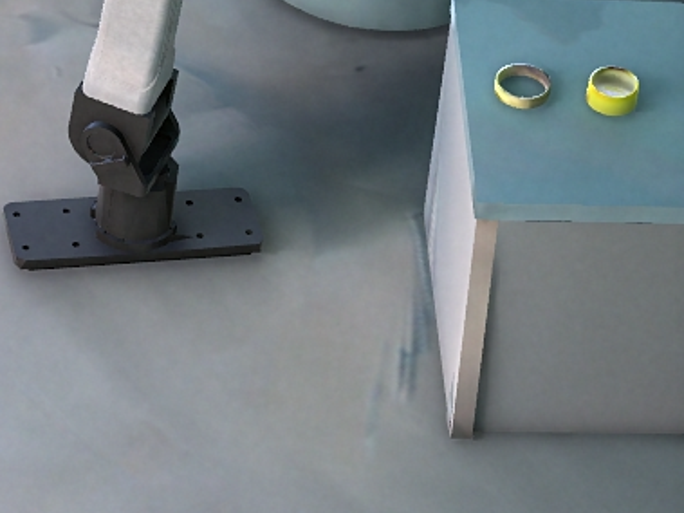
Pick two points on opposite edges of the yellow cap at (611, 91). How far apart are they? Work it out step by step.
True size ~ 3.9 cm
Edge pixels: (586, 91), (638, 91)
Size in pixels = 638 - 586 = 52 px
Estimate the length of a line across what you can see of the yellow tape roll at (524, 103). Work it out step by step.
True size ~ 4.5 cm
Edge pixels: (494, 85), (552, 85)
Size in pixels = 552 - 494 = 58 px
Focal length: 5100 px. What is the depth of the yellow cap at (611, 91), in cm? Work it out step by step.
Distance from the camera = focal length * true size / size in pixels = 5100 * 3.9 / 52 = 382.5 cm
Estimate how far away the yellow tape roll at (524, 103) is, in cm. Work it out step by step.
Distance from the camera = focal length * true size / size in pixels = 5100 * 4.5 / 58 = 395.7 cm
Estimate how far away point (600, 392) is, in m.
3.877
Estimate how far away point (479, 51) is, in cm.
387.7
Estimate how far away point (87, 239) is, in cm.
401.2
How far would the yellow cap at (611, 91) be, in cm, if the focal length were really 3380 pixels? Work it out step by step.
Distance from the camera = focal length * true size / size in pixels = 3380 * 3.9 / 52 = 253.5 cm
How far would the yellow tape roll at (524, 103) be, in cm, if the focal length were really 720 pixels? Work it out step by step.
Distance from the camera = focal length * true size / size in pixels = 720 * 4.5 / 58 = 55.9 cm
